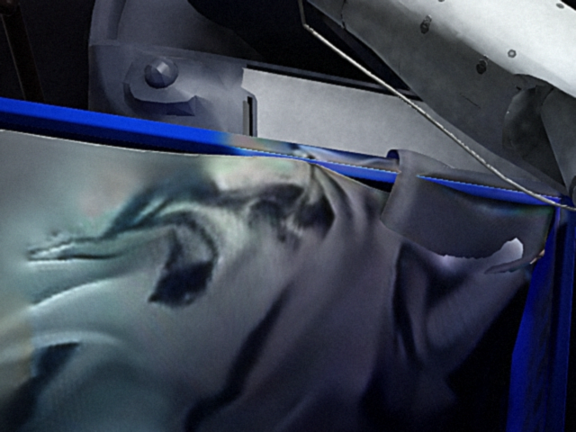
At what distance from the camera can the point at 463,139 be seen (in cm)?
152.8

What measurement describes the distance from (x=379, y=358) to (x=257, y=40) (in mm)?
499

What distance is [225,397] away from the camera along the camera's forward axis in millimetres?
1232

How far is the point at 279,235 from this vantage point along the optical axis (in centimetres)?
123.2

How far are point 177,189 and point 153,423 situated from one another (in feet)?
0.76

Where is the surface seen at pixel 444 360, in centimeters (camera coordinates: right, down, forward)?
(15.6, 14.4, 128.6)

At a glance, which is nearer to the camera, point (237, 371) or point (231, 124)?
point (237, 371)

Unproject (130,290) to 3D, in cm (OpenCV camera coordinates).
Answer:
(-14.9, 7.0, 121.9)

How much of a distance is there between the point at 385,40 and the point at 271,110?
2.185 ft

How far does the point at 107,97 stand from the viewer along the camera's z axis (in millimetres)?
1571

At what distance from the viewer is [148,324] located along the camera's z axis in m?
1.22

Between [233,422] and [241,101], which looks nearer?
[233,422]

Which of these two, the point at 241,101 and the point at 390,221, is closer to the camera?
the point at 390,221

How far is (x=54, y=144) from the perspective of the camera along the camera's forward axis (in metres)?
1.26

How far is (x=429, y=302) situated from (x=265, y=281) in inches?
6.60

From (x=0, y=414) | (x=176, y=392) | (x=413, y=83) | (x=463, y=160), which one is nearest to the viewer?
(x=413, y=83)

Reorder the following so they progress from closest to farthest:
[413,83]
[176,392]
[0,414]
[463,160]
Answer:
[413,83] < [0,414] < [176,392] < [463,160]

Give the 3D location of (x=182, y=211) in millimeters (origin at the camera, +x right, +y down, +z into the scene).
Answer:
(-102, -4, 1243)

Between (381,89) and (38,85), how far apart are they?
45.5cm

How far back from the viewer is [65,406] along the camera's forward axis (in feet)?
3.69

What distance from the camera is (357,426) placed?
4.064ft

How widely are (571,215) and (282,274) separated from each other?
28.2 cm

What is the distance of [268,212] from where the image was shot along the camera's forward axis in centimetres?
123.3
